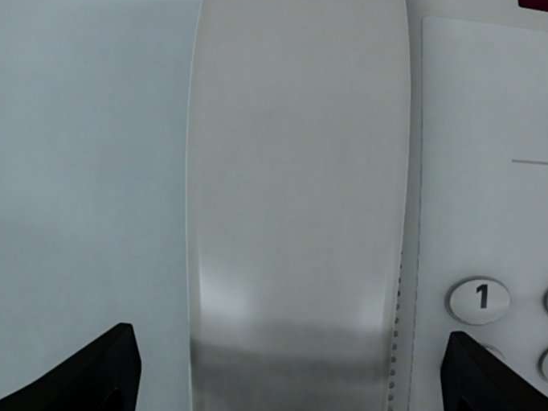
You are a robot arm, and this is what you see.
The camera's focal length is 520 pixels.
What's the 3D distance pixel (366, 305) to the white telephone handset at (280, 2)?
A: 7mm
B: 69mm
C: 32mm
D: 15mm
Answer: B: 69mm
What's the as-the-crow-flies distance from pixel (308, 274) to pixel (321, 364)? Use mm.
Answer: 18mm
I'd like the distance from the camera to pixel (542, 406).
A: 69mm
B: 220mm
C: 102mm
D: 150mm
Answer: A: 69mm
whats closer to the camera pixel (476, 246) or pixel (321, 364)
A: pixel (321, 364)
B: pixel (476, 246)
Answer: A: pixel (321, 364)
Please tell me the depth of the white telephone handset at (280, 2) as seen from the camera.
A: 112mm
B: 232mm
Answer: A: 112mm
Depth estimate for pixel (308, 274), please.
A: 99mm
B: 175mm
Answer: A: 99mm
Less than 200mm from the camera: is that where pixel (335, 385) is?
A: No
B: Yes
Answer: B: Yes
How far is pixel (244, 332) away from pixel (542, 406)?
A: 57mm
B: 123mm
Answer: A: 57mm
